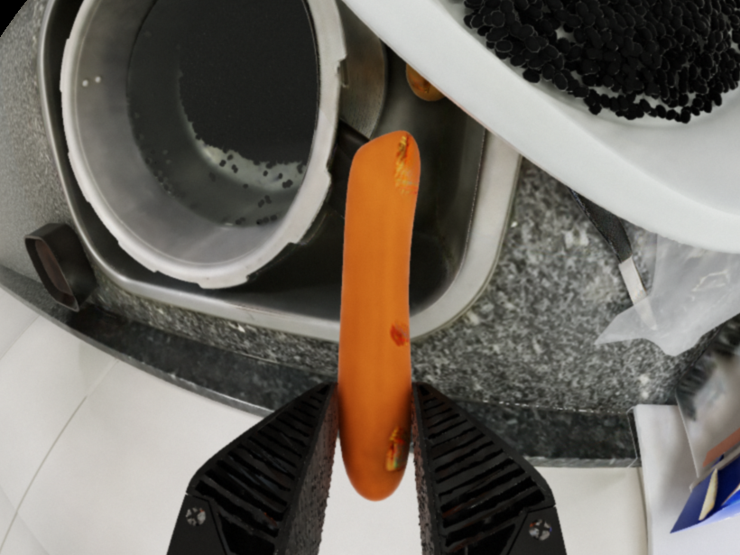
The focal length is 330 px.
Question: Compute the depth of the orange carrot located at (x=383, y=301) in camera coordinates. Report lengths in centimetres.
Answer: 9.9 cm.

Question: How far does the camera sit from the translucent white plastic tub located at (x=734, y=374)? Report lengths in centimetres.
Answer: 12.5 cm.

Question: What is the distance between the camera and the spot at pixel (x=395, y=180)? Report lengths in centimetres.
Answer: 11.6 cm.

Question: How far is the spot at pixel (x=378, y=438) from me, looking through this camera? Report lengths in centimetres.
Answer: 7.9 cm.

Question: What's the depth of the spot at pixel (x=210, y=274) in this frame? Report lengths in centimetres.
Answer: 26.0 cm.

